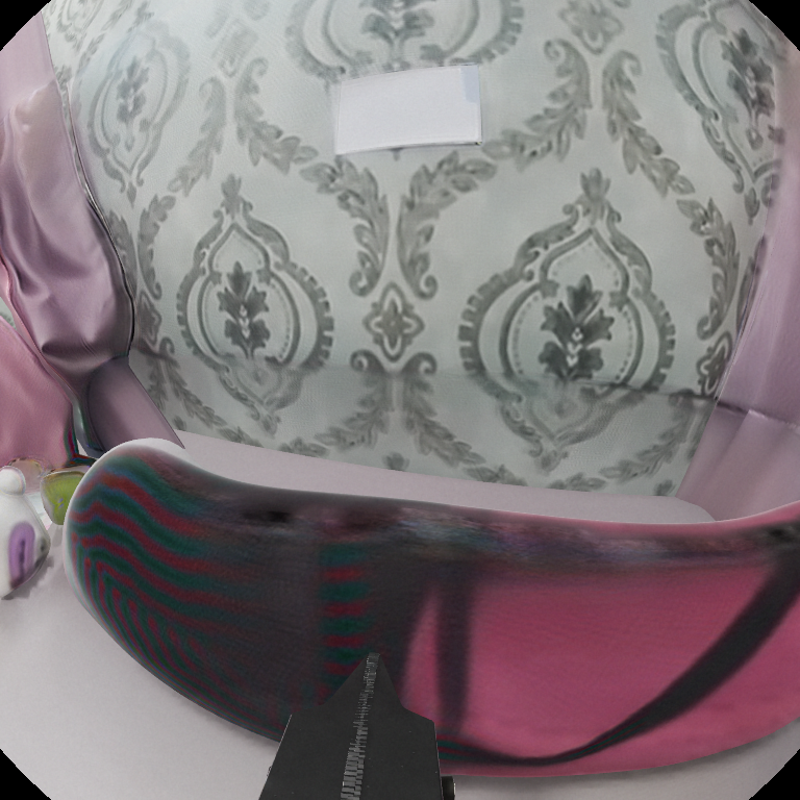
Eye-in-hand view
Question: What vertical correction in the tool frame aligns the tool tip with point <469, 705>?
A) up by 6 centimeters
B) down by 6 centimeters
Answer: B) down by 6 centimeters

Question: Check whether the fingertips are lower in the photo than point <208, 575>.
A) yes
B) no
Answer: A) yes

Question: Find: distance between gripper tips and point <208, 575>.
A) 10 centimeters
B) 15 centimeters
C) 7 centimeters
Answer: A) 10 centimeters

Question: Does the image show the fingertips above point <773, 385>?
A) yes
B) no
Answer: B) no

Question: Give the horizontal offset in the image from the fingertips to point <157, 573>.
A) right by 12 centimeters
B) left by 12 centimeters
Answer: B) left by 12 centimeters

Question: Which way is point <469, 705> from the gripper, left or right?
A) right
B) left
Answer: A) right

